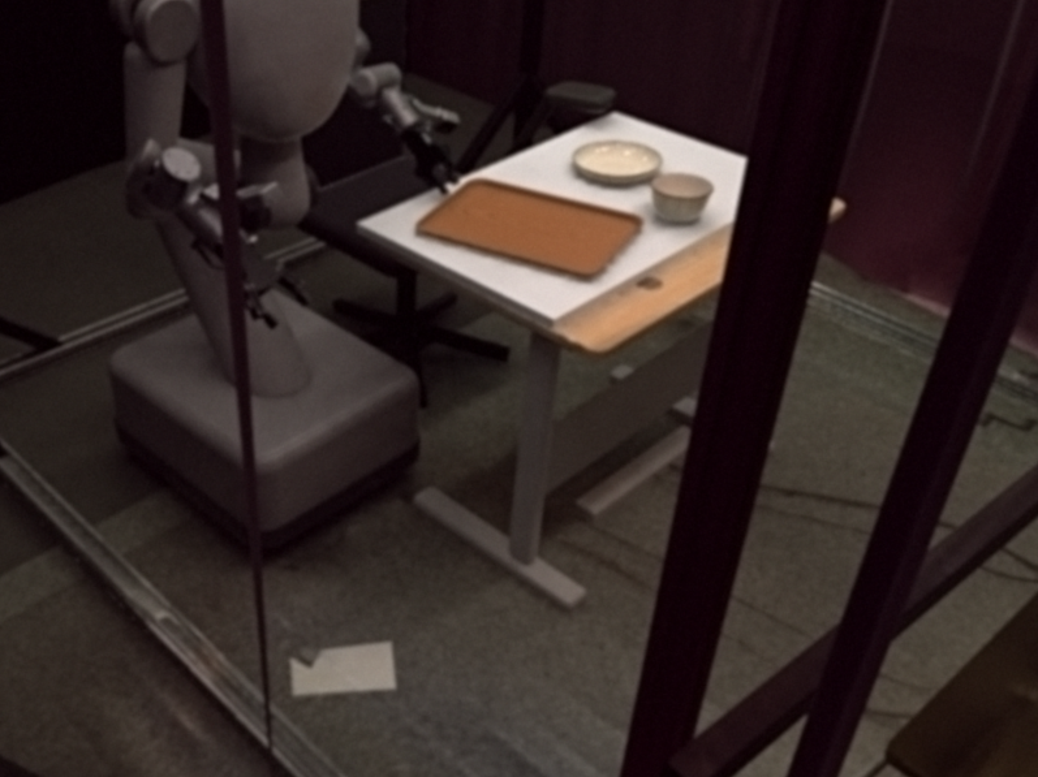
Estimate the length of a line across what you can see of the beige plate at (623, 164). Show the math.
True size ≈ 18.2 cm
Opposite edges: (573, 161), (662, 161)
Apparent size = 662 - 573 = 89 px
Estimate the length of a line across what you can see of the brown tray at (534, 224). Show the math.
True size ≈ 37.1 cm
Opposite edges: (439, 205), (621, 249)
Apparent size = √((621 - 439)² + (249 - 205)²) = 187 px
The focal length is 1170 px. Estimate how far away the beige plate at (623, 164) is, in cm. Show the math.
Depth = focal length × true size / apparent size = 1170 × 18.2 / 89 = 239.3 cm
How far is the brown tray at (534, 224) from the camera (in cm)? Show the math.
Depth = focal length × true size / apparent size = 1170 × 37.1 / 187 = 232.1 cm
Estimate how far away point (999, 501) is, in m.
1.460
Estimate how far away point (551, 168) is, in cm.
245.7
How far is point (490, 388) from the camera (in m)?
2.926
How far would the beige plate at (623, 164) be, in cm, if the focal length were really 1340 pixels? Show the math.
Depth = focal length × true size / apparent size = 1340 × 18.2 / 89 = 274.0 cm
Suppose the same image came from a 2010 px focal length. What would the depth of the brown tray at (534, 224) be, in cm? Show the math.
Depth = focal length × true size / apparent size = 2010 × 37.1 / 187 = 398.8 cm
